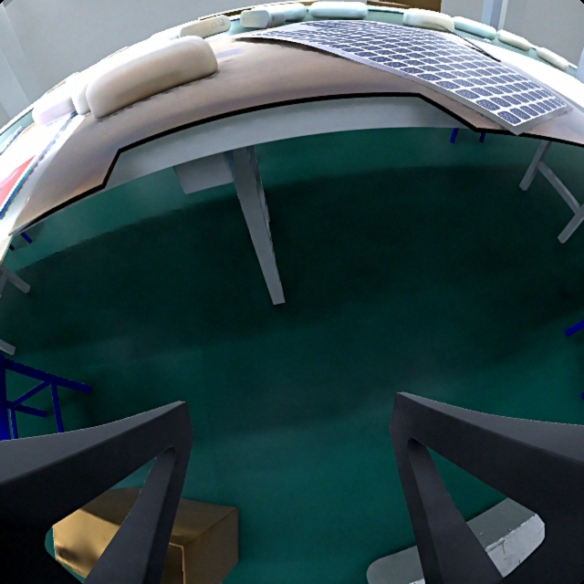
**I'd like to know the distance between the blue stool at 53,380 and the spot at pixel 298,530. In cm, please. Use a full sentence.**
The Euclidean distance from the blue stool at 53,380 to the spot at pixel 298,530 measures 88.4 cm.

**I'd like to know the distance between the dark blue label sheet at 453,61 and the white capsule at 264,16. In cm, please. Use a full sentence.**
The Euclidean distance from the dark blue label sheet at 453,61 to the white capsule at 264,16 measures 29.3 cm.

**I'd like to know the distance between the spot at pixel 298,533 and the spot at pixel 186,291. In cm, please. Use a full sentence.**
The Euclidean distance from the spot at pixel 298,533 to the spot at pixel 186,291 measures 89.5 cm.

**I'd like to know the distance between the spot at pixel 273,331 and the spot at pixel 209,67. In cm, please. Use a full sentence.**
The Euclidean distance from the spot at pixel 273,331 to the spot at pixel 209,67 measures 79.8 cm.

